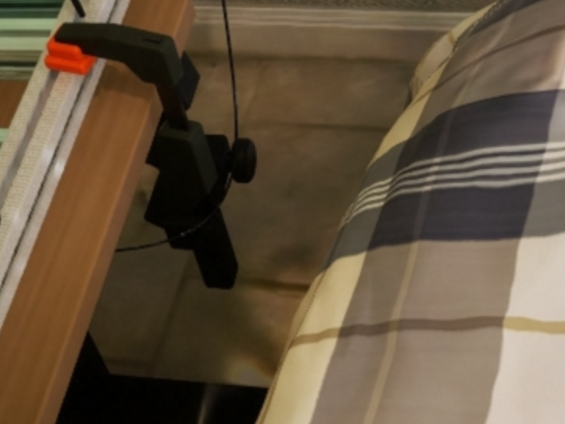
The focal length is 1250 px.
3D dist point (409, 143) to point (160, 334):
82.1 cm
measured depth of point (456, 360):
83.0 cm
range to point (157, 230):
188.3 cm
